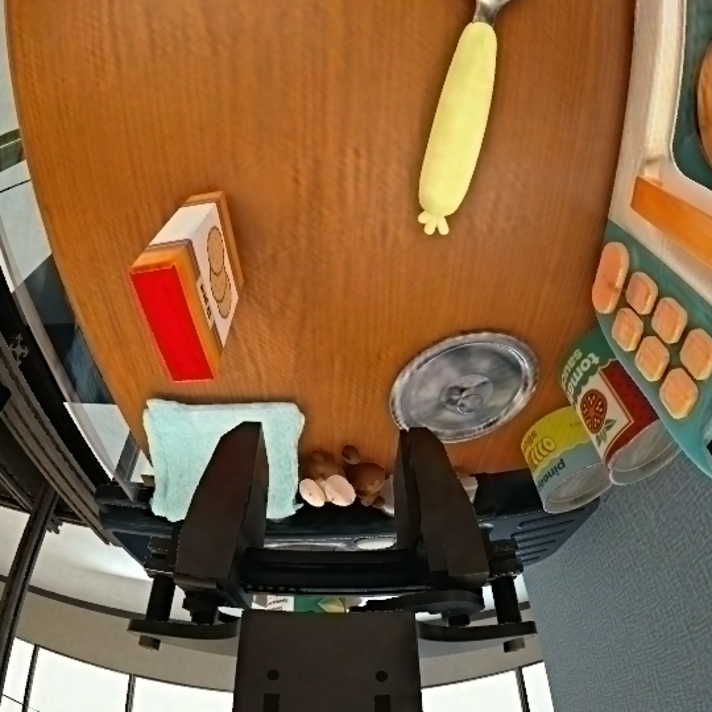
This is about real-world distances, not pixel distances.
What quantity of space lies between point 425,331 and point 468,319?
26mm

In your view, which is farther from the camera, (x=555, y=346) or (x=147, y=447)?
(x=147, y=447)

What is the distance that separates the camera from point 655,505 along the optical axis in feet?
0.86

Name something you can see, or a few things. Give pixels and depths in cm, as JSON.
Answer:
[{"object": "silver saucepan lid", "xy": [459, 368], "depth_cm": 23.9}]

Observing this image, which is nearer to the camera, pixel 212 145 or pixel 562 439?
pixel 212 145

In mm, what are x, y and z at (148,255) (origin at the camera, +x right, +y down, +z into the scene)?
(-66, -31, 113)

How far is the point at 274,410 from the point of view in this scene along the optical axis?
243 millimetres

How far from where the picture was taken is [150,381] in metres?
0.23

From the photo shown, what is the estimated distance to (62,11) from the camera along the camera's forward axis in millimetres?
92

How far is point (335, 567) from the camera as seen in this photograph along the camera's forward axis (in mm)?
94

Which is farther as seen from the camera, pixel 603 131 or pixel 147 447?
pixel 147 447

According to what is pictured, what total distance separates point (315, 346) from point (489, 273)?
0.10 metres

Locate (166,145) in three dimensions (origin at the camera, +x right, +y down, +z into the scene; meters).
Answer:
(-0.081, -0.090, 0.144)

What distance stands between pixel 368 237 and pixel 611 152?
0.14 metres

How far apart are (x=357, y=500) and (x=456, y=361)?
143mm

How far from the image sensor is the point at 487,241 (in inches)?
7.38

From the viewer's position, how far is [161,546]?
0.09 meters

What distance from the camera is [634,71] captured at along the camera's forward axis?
12.1cm
